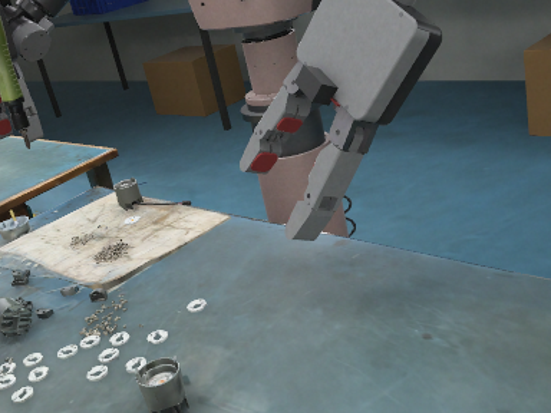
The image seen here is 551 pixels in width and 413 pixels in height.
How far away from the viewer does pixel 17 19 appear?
1.362m

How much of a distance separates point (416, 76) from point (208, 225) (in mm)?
502

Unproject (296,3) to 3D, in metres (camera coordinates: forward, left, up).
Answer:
(1.134, -0.034, 0.338)

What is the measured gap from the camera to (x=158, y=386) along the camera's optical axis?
65.8 cm

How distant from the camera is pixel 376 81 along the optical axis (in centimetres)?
67.1

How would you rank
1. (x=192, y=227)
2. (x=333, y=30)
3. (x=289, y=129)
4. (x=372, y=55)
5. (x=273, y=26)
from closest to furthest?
(x=372, y=55), (x=333, y=30), (x=289, y=129), (x=192, y=227), (x=273, y=26)

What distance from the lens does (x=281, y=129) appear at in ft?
2.640

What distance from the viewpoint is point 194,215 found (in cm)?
113.7

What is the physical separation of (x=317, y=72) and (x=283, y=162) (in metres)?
0.561

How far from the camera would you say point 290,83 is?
0.780 meters

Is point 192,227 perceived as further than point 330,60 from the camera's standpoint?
Yes

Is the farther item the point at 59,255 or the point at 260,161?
the point at 59,255

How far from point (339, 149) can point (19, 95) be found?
2.249 feet

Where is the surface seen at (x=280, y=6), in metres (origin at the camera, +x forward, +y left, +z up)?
(1.122, -0.008, 0.330)

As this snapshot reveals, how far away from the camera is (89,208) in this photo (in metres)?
1.264

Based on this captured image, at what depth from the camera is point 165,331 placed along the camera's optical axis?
0.823 meters

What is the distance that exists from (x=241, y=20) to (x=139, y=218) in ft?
1.255

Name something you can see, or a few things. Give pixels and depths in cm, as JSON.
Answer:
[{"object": "grey lamp housing", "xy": [128, 187], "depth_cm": 120.1}, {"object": "off-white board", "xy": [76, 267], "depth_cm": 104.2}]
